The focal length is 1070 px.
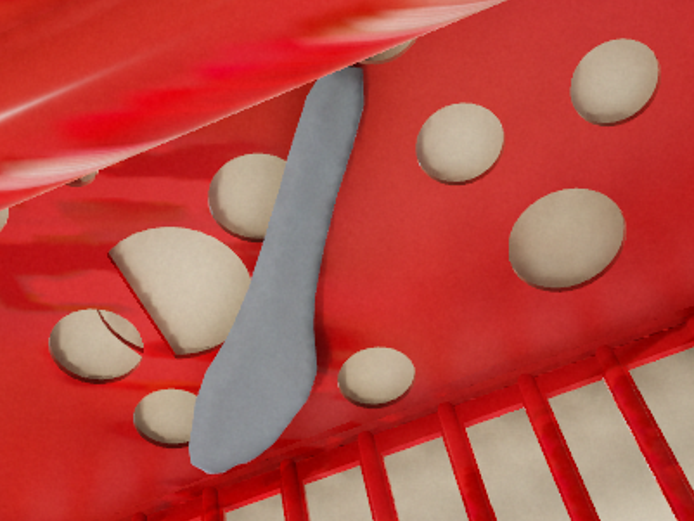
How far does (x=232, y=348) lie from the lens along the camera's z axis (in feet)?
0.599

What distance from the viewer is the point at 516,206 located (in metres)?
0.177

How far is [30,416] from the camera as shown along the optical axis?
0.190 m

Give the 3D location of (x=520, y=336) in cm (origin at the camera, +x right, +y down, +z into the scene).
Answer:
(3.1, 1.4, 19.1)

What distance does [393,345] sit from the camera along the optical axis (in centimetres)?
18.9

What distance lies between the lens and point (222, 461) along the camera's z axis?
7.72 inches

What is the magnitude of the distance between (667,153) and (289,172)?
61 millimetres

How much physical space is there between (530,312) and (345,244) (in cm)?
3.6

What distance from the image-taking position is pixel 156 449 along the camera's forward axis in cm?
19.7

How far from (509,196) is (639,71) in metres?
0.027

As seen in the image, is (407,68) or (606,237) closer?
(407,68)

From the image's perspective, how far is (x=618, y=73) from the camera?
0.553 ft

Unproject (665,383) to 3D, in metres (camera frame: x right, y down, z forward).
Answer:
(0.061, 0.023, 0.203)

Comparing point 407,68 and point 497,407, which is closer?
point 407,68

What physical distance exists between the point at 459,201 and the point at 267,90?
0.277 ft

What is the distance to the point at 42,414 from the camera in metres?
0.190

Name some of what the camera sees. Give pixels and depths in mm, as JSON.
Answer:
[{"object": "grey knife", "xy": [255, 416], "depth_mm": 190}]
